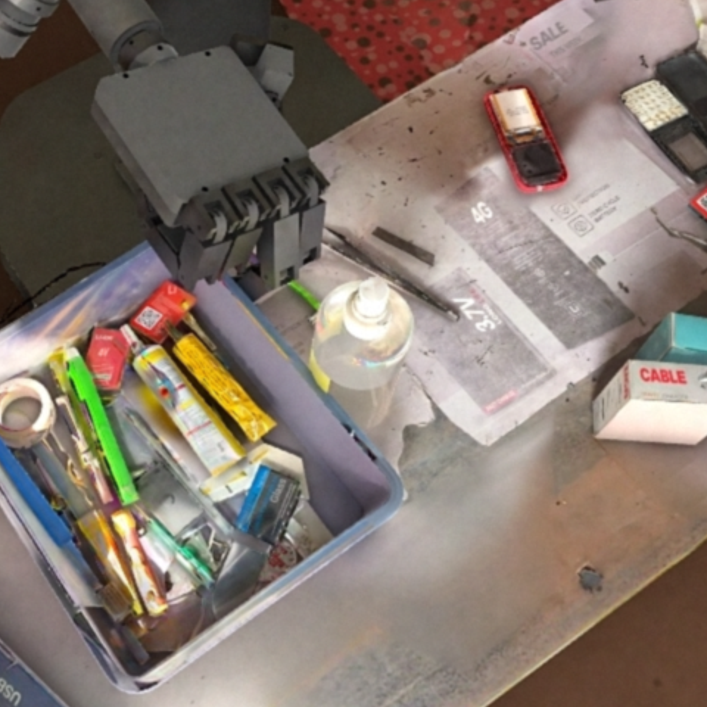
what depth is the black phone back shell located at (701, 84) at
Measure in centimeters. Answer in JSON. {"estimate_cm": 99.0}
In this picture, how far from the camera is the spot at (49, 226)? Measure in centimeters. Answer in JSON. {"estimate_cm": 130.9}
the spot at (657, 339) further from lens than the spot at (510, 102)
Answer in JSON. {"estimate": false}
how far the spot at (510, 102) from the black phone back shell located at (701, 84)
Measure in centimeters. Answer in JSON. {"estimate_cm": 18.1}
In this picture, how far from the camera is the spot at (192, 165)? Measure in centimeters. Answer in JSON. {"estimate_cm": 71.3}
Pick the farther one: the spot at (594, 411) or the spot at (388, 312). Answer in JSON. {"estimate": "spot at (594, 411)"}
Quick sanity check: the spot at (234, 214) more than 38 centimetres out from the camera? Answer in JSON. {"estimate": true}
